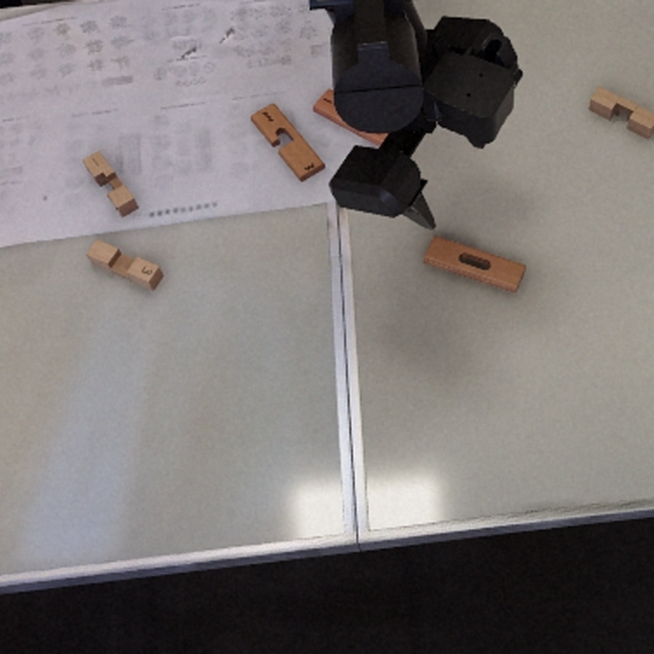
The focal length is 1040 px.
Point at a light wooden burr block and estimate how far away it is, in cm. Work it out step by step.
Position in the image: (113, 265)
Endpoints: (88, 249), (160, 280)
Span in pixels = √((160 − 88)² + (280 − 249)²) = 78 px
Real span ≈ 7.1 cm
Depth = focal length × real span / span in pixels = 1040 × 7.1 / 78 = 94.7 cm
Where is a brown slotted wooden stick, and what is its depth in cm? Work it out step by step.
Position in the image: (506, 277)
Endpoints: (429, 249), (522, 280)
Span in pixels = √((522 − 429)² + (280 − 249)²) = 98 px
Real span ≈ 9.0 cm
Depth = focal length × real span / span in pixels = 1040 × 9.0 / 98 = 95.5 cm
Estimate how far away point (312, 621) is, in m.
1.50
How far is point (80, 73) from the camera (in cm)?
104.0
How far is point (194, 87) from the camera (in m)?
1.03
